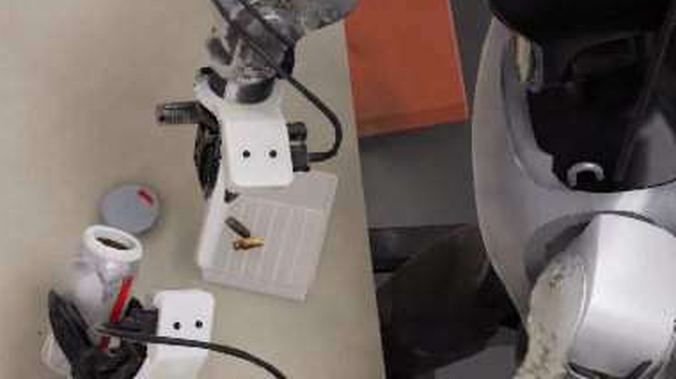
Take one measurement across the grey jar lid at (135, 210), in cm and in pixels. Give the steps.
True size ≈ 5.1 cm
Edges: (105, 198), (159, 220)
Apparent size = √((159 - 105)² + (220 - 198)²) = 58 px
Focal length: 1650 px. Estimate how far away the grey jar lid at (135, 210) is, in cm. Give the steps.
Depth = focal length × true size / apparent size = 1650 × 5.1 / 58 = 145.1 cm
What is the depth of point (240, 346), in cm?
132.5
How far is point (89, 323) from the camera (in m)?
1.229
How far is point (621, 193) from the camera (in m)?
1.043
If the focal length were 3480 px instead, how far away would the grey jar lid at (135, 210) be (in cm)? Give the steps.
Depth = focal length × true size / apparent size = 3480 × 5.1 / 58 = 306.0 cm
